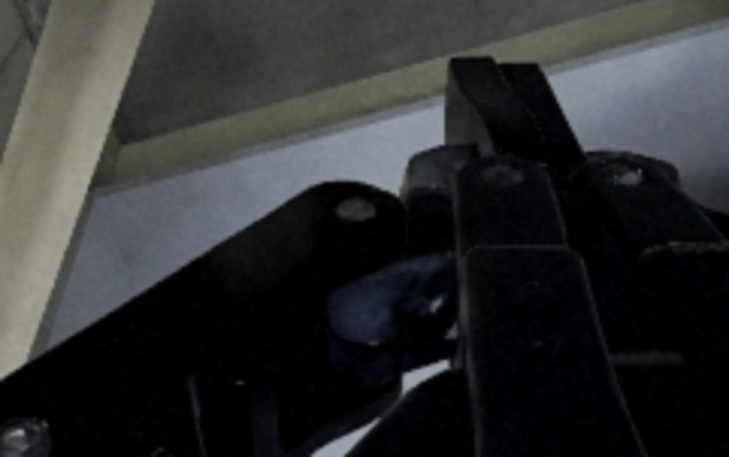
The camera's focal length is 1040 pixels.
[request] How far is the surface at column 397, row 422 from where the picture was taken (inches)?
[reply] approximately 3.6in
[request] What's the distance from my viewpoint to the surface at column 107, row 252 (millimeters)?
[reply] approximately 852mm
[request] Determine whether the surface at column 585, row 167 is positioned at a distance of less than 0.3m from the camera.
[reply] yes
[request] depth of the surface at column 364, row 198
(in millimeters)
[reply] approximately 120mm
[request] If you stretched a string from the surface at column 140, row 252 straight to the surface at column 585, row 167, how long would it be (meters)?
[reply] approximately 0.789m
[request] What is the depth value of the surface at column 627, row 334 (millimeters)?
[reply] approximately 112mm
